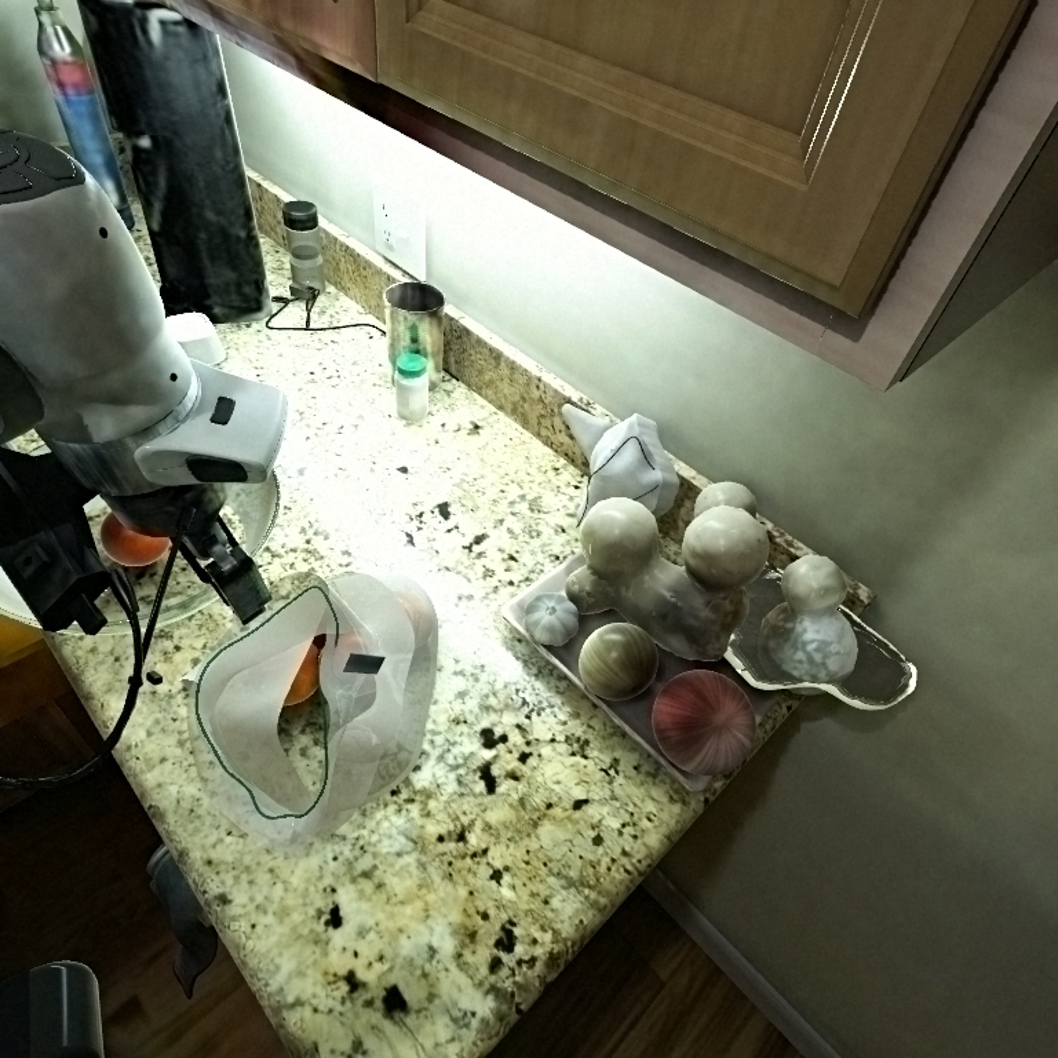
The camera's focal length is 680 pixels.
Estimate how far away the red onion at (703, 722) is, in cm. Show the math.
True size ≈ 9.6 cm
Edges: (703, 669), (703, 775)
Size in pixels = 775 - 669 = 106 px
Distance from the camera = focal length * true size / size in pixels = 680 * 9.6 / 106 = 61.6 cm
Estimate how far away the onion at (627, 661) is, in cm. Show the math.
True size ≈ 7.9 cm
Edges: (578, 661), (658, 661)
Size in pixels = 658 - 578 = 80 px
Distance from the camera = focal length * true size / size in pixels = 680 * 7.9 / 80 = 67.2 cm
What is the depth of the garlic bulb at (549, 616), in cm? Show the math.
True size ≈ 5.8 cm
Edges: (531, 599), (570, 637)
Size in pixels = sqrt((570 - 531)^2 + (637 - 599)^2) = 54 px
Distance from the camera = focal length * true size / size in pixels = 680 * 5.8 / 54 = 73.0 cm
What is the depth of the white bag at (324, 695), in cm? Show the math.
True size ≈ 27.2 cm
Edges: (214, 805), (427, 593)
Size in pixels = sqrt((427 - 214)^2 + (805 - 593)^2) = 301 px
Distance from the camera = focal length * true size / size in pixels = 680 * 27.2 / 301 = 61.4 cm
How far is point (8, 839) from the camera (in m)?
1.39
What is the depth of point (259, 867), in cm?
57.8
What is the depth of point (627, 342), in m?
0.82
